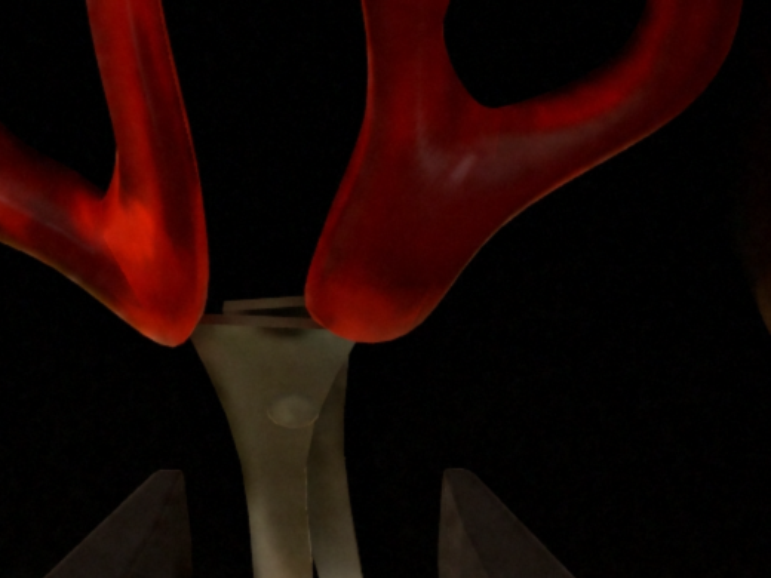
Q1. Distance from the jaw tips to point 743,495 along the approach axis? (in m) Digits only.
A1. 0.022

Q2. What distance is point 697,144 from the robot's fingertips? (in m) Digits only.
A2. 0.057

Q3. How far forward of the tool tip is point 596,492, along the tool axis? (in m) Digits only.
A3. 0.022

